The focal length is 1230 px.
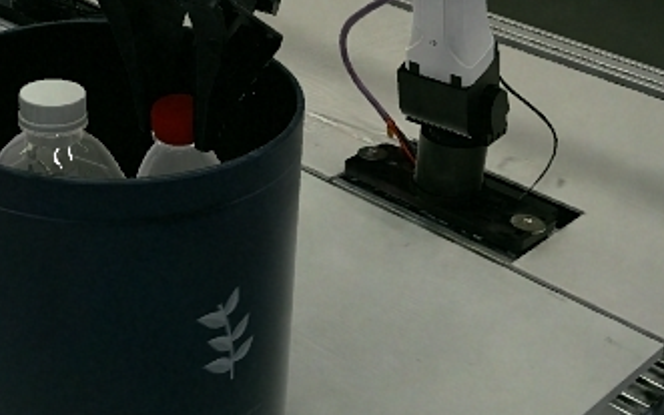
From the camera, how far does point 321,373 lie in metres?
0.91

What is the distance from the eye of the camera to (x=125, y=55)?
2.244 ft

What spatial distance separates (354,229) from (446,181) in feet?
0.31

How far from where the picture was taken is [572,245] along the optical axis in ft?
3.61

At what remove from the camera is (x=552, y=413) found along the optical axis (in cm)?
89.5

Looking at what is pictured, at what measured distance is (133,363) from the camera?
0.65 meters

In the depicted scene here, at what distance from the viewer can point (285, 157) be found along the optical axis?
660mm

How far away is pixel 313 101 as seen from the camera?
1.32 meters

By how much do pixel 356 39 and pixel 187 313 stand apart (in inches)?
35.16

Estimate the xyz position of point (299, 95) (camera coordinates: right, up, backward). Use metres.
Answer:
(-0.018, 0.064, -0.699)

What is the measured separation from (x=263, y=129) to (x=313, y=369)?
220 millimetres

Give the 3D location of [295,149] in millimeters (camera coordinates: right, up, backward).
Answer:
(-20, 32, -674)

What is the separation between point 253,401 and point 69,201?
0.603ft

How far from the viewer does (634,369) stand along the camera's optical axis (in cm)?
95.1

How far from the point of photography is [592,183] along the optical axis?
47.61 inches

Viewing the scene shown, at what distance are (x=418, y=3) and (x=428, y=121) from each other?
0.12 metres

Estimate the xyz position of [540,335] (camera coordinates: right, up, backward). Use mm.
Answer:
(162, -99, -979)

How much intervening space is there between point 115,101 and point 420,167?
1.260 ft
